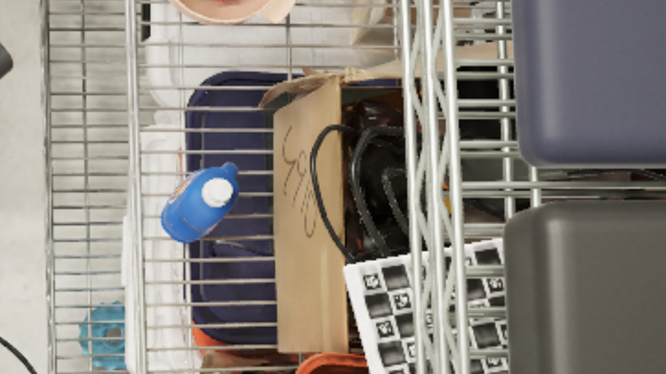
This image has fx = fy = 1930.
the spot at (x=542, y=244) vs the spot at (x=43, y=2), which is further away
A: the spot at (x=542, y=244) B: the spot at (x=43, y=2)
B
For this image, is the spot at (x=281, y=131) less than 3 m away from the camera?
A: No B: Yes
B
How much is the distance from the spot at (x=32, y=88) to the spot at (x=516, y=46)?
A: 0.9 m B: 1.6 m
B
Estimate how far from the lens the spot at (x=516, y=46) is.
A: 0.6 m B: 0.9 m
B
